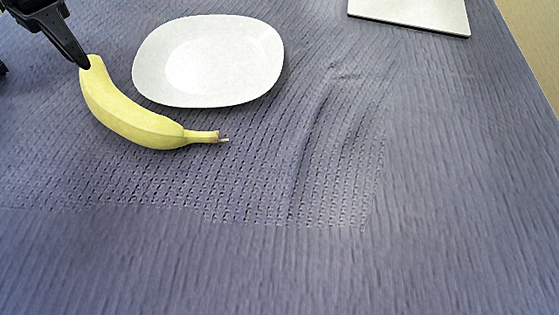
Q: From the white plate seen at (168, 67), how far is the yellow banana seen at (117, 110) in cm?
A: 12.4 centimeters
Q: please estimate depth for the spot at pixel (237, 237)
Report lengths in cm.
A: 39.4 centimeters
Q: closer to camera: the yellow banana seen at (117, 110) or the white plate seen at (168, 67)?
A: the yellow banana
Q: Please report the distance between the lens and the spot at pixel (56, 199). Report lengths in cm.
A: 41.2 centimeters
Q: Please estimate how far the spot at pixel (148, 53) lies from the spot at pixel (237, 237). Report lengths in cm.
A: 30.3 centimeters
